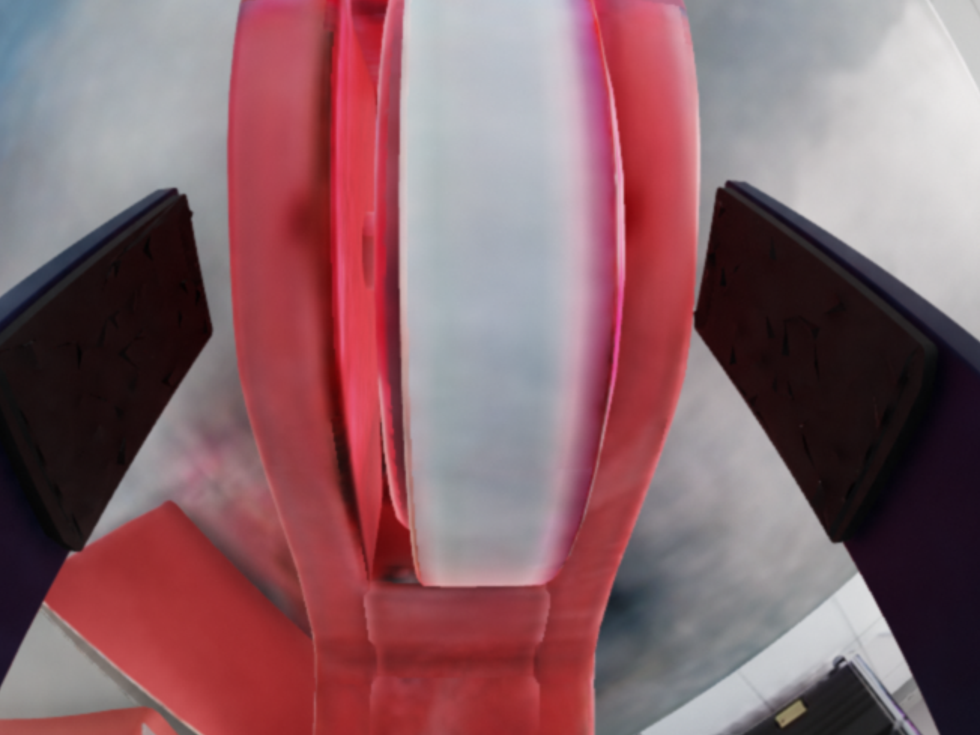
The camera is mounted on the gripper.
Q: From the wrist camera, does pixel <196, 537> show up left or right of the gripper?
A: Left
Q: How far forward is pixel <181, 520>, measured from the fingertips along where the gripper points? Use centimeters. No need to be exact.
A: 2 cm
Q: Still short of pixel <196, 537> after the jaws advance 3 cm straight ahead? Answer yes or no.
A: No
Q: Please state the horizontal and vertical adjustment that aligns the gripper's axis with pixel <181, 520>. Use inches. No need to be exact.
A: 3 in to the left and 3 in down
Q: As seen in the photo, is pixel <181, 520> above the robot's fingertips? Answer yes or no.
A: No
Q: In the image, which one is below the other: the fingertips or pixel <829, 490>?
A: Pixel <829, 490>
